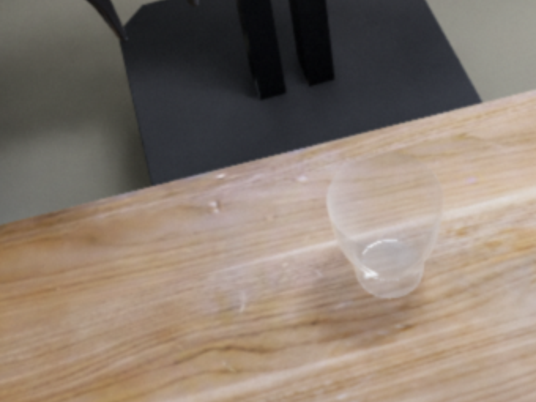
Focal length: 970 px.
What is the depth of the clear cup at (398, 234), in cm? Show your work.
True size ≈ 11.3 cm
Edge pixels: (360, 156), (420, 277)
Size in the image = sqrt((420 - 360)^2 + (277 - 156)^2) = 135 px
Distance = focal length * true size / size in the image = 970 * 11.3 / 135 = 81.2 cm
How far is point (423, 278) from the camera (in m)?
0.817
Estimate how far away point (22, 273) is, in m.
0.873
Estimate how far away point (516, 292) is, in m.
0.797
